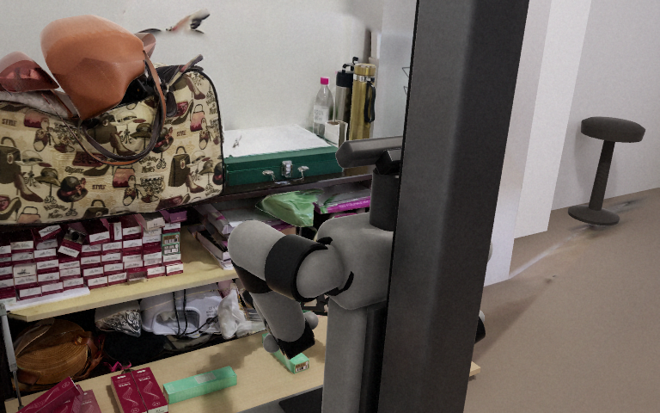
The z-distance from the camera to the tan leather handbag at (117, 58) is 1.24 m.
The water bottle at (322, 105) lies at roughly 1.94 m from the camera.
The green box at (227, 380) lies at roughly 1.58 m from the camera.
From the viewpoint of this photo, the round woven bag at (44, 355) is 1.56 m away.
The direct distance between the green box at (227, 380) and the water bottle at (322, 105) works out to 0.86 m.
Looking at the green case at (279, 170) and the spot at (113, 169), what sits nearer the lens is the spot at (113, 169).
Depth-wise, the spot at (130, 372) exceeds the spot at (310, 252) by 0.63 m.
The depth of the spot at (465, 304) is 0.93 m.
